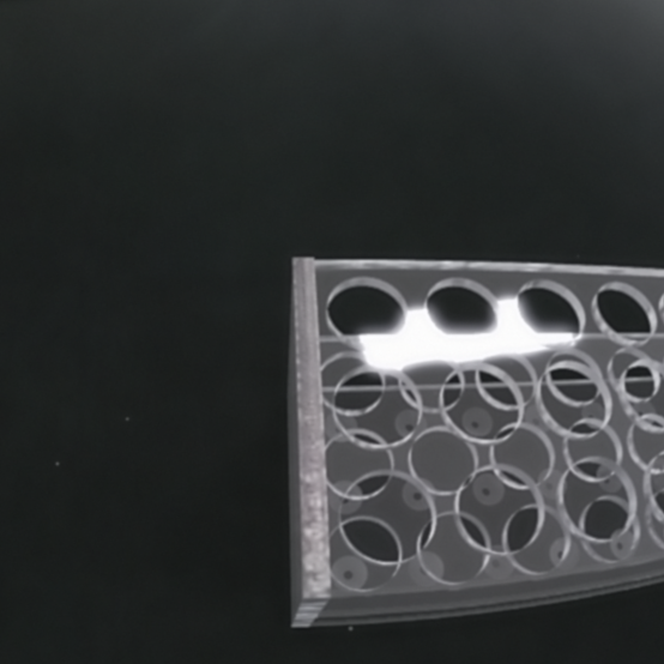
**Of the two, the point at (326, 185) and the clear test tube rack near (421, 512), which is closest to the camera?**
clear test tube rack near (421, 512)

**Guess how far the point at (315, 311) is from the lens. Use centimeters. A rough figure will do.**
13

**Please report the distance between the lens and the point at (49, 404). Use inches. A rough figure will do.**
8

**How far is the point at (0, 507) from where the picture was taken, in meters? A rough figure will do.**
0.17

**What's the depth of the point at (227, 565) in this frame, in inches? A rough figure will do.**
7

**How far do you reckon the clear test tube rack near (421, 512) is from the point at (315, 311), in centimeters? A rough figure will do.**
6

